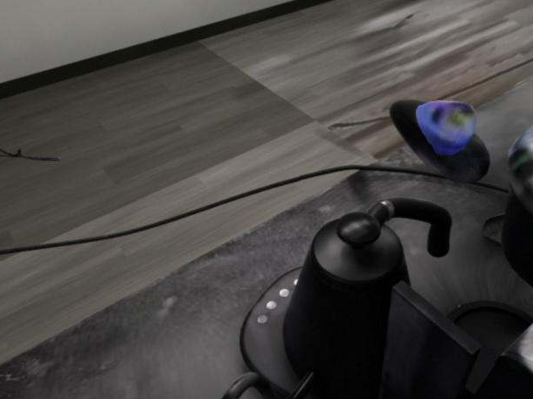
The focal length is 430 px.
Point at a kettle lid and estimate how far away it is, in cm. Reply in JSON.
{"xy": [357, 257], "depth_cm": 33.3}
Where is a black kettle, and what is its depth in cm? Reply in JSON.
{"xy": [338, 368], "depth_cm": 36.8}
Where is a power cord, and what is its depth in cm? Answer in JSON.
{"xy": [280, 183], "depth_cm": 70.5}
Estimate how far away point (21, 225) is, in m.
1.813
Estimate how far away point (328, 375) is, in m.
0.376
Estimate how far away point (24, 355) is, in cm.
46.5
